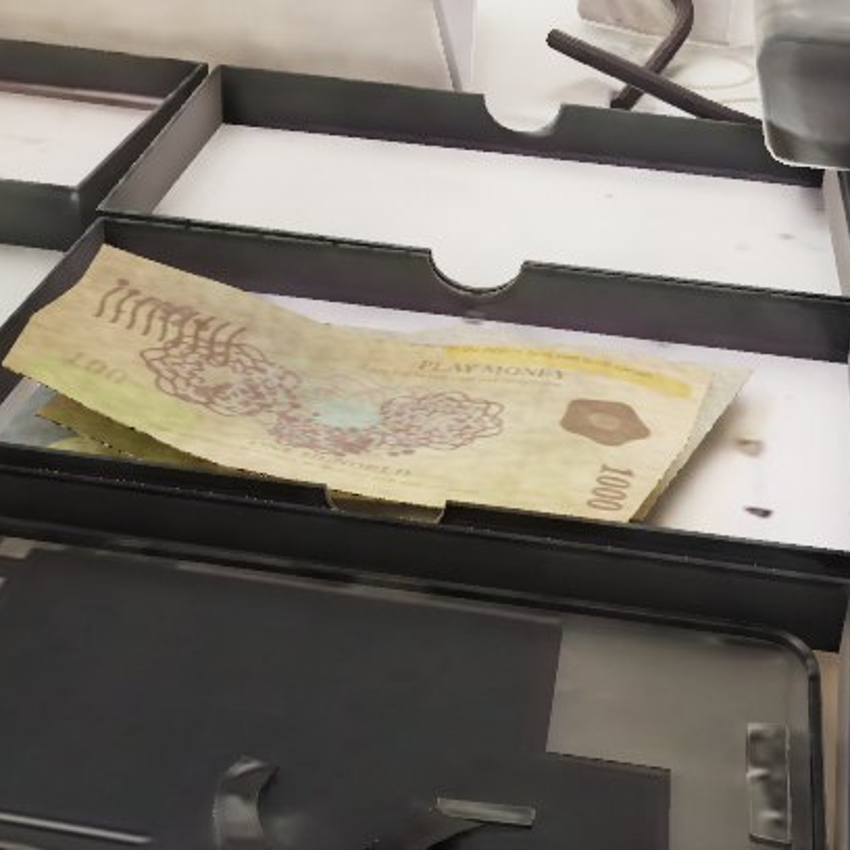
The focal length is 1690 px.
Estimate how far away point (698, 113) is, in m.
0.499
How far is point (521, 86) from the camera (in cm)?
53.5
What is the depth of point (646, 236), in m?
0.433
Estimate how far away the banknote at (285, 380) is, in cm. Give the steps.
Physical span ≈ 12.8 cm
Edges: (25, 328), (673, 460)
Span in the image = √((673 - 25)² + (460 - 328)²) = 661 px
Distance from the camera = focal length · physical span / span in the image = 1690 · 12.8 / 661 = 32.7 cm
